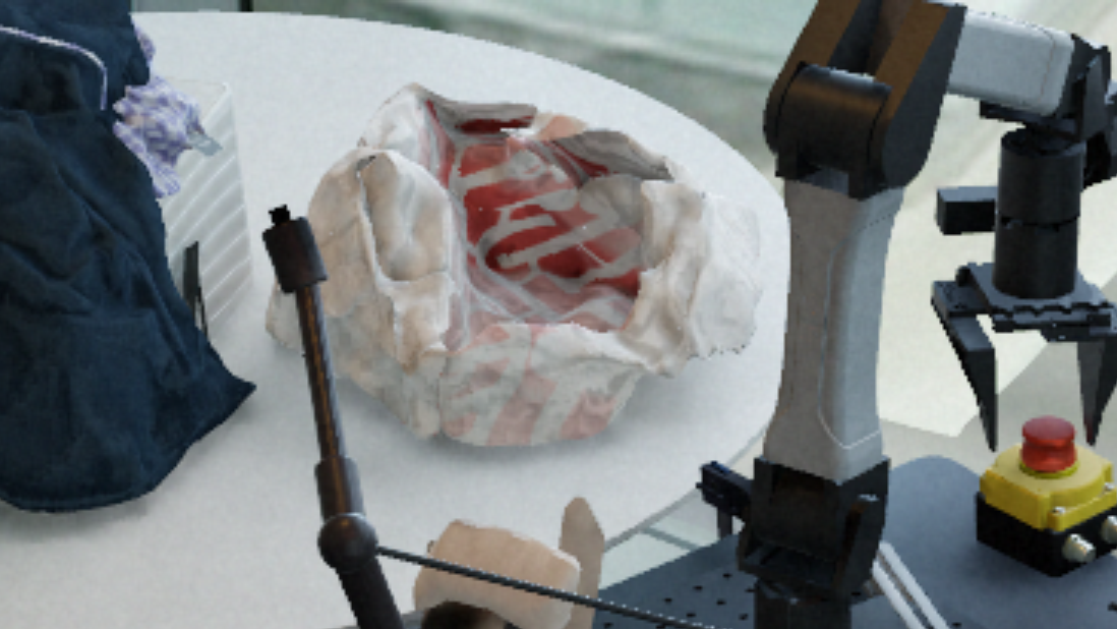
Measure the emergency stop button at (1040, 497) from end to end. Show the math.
Actual span ≈ 10.1 cm
Opposite edges: (998, 455), (1098, 555)
Apparent span = √((1098 − 998)² + (555 − 455)²) = 141 px
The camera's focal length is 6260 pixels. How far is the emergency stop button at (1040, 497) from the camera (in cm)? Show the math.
Distance from the camera = focal length × actual span / apparent span = 6260 × 10.1 / 141 = 448.4 cm
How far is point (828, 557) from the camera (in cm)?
404.6
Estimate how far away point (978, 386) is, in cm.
420.2
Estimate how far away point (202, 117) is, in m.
4.538
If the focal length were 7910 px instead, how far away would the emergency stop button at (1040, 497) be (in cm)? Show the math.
Distance from the camera = focal length × actual span / apparent span = 7910 × 10.1 / 141 = 566.6 cm
